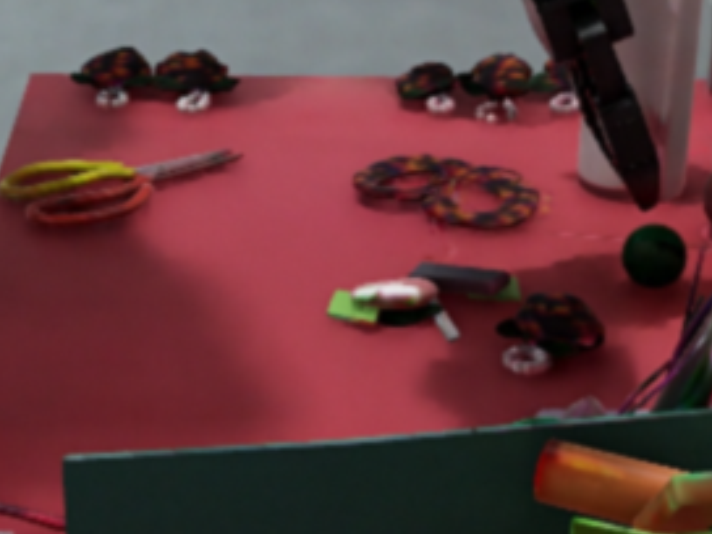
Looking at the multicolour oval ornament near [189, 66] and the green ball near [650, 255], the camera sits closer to the green ball.
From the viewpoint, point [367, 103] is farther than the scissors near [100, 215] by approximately 0.25 meters.
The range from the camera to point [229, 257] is 1.42 meters.
